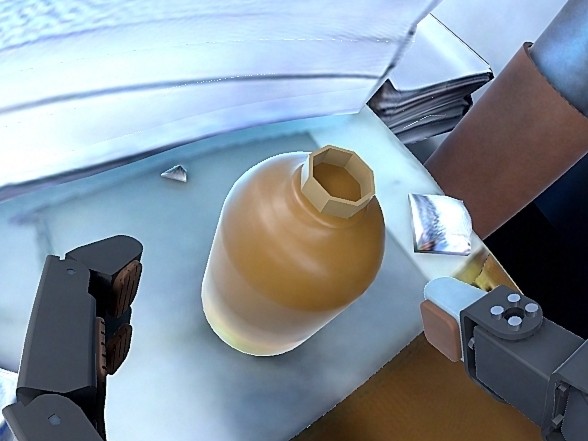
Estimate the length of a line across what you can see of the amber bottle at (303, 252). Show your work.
True size ≈ 6.3 cm
Edge pixels: (216, 229), (377, 273)
Apparent size = √((377 - 216)² + (273 - 229)²) = 167 px
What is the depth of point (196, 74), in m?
0.191
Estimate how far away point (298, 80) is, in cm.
24.0
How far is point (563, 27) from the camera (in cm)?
35.0
